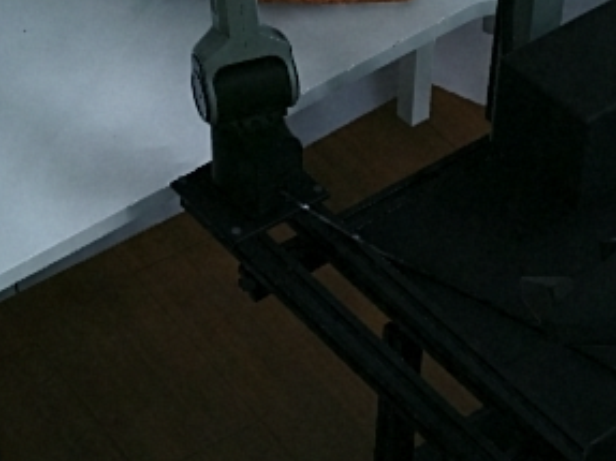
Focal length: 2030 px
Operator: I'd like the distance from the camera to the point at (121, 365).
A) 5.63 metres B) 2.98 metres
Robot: B
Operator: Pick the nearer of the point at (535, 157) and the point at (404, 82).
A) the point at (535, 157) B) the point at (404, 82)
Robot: A
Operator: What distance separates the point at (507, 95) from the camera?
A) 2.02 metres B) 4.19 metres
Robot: A
